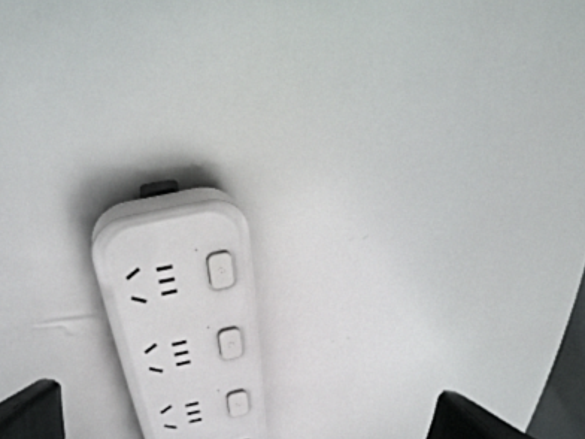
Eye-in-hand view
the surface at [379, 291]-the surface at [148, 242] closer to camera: The surface at [148, 242]
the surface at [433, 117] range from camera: 26.3 cm
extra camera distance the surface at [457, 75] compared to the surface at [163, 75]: 5.1 cm
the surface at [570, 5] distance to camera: 26.9 cm
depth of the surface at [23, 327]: 22.2 cm
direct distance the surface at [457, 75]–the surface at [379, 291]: 13.5 cm
